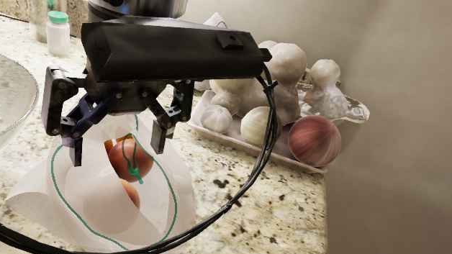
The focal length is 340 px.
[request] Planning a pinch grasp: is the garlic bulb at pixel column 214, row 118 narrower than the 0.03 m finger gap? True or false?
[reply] false
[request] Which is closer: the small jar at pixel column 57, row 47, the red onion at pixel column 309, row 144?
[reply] the red onion
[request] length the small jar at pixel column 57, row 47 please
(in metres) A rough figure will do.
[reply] 0.07 m
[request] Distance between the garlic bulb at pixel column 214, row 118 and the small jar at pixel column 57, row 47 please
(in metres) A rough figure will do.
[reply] 0.42 m
